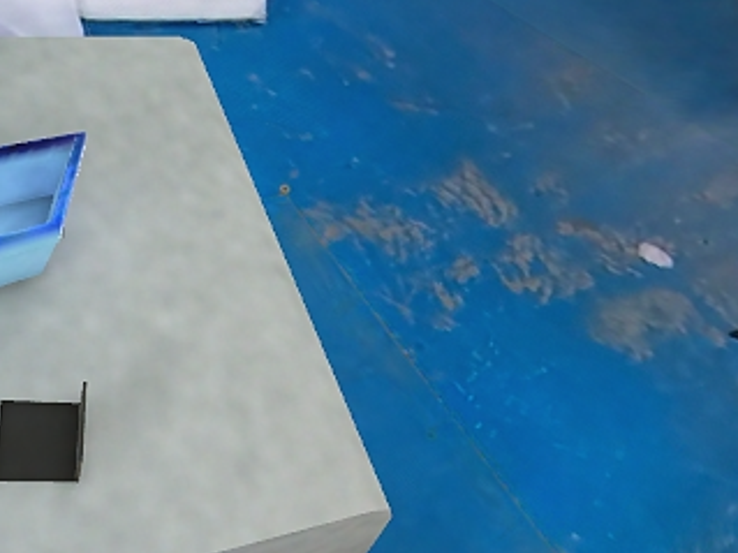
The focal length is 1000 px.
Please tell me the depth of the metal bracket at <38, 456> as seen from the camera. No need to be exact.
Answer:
89 centimetres
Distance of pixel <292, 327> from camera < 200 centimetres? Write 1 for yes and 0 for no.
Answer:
1
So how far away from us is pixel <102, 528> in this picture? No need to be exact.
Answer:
87 centimetres
